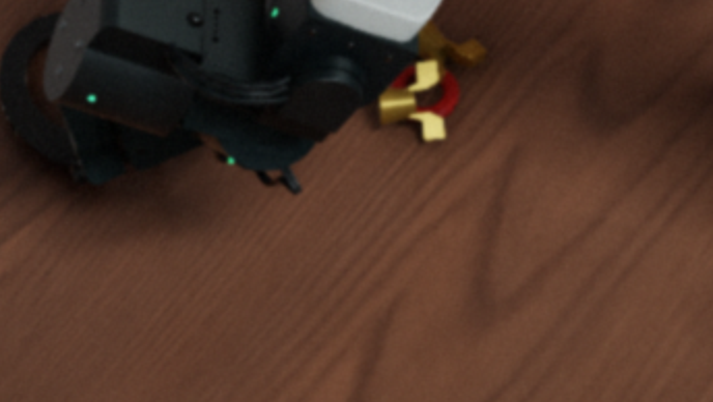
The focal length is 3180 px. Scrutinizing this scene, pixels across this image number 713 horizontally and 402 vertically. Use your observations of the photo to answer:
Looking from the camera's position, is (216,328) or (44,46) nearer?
(216,328)

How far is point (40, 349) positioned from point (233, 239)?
11.8cm

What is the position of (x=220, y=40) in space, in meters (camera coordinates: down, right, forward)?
(-0.075, -0.063, 1.475)

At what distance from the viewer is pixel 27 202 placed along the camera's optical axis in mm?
1693

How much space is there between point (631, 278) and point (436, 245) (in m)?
0.103

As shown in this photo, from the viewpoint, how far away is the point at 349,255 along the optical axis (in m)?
1.660

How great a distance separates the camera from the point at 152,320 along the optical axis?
1644 mm

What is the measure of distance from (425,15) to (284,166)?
12.7cm

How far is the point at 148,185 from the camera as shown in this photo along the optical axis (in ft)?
5.557

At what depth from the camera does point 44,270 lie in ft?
5.467

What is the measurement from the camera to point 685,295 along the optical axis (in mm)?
1632

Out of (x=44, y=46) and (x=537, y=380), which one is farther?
(x=44, y=46)

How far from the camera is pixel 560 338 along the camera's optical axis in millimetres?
1622

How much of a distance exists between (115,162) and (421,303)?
0.174 meters

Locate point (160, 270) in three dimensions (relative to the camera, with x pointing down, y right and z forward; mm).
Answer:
(36, -102, 1662)

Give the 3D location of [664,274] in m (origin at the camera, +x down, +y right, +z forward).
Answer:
(0.038, 0.158, 1.641)

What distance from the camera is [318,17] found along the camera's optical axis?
4.660ft

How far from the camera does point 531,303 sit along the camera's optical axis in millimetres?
1635

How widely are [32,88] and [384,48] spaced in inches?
13.97

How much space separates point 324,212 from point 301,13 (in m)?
0.267
